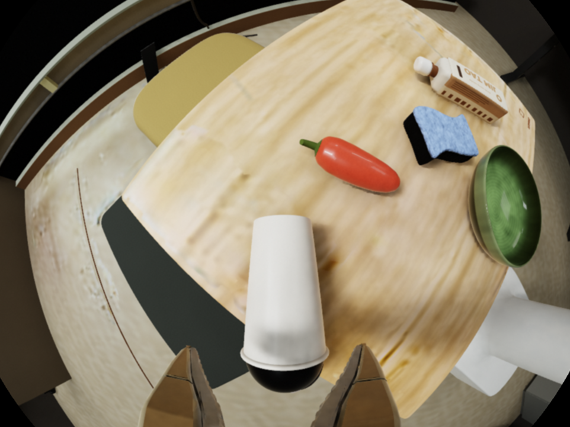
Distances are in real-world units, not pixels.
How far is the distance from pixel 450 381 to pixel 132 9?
2111 mm

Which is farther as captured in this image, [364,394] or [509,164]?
[509,164]

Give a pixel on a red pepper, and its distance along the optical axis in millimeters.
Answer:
(382, 176), 243 millimeters

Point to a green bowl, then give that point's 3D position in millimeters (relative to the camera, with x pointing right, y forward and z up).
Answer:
(493, 185), at (350, 261, 48)

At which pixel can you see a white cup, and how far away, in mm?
(279, 254), 201 mm

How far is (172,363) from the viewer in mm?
91

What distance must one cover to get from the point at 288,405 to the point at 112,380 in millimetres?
836

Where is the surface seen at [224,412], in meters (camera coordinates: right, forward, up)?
(-0.239, 0.628, -0.796)

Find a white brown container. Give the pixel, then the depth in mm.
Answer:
(450, 78), 255 mm

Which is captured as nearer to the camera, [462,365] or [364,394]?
[364,394]

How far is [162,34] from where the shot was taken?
698mm

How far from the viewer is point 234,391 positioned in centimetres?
64.6

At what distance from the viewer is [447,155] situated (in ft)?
0.87

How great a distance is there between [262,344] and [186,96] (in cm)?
82.6

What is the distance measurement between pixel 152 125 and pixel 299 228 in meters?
0.76

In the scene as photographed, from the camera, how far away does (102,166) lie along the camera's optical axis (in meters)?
0.78

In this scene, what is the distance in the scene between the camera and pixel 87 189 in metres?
0.76

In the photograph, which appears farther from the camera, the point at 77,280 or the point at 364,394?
the point at 77,280

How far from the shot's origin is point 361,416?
5.0 centimetres

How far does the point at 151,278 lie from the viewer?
69.7 cm

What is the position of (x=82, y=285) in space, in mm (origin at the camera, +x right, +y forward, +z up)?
(-927, 698, -327)
